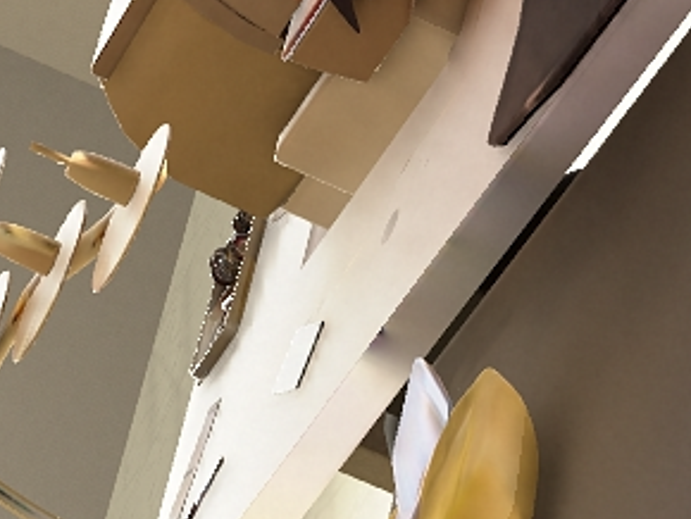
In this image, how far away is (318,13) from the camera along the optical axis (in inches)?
119.94

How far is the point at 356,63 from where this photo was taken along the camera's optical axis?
307.3 cm

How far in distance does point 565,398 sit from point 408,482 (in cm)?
12.7

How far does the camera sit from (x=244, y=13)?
3097 mm

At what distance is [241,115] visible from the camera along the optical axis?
10.468 feet

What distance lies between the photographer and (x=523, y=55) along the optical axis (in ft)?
9.180

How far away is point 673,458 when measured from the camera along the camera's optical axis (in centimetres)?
227.0

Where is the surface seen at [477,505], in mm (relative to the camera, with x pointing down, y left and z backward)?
(138, -74, -2457)

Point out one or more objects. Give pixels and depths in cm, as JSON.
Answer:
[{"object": "cream thread stand pole", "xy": [34, 517], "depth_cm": 321.3}, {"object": "white pointed scrap", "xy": [422, 394], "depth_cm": 263.0}]

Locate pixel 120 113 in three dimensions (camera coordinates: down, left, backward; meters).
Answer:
(-0.108, 0.165, -3.223)

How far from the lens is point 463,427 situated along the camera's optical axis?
8.345ft

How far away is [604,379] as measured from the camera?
2456mm

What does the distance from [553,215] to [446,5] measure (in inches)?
14.90
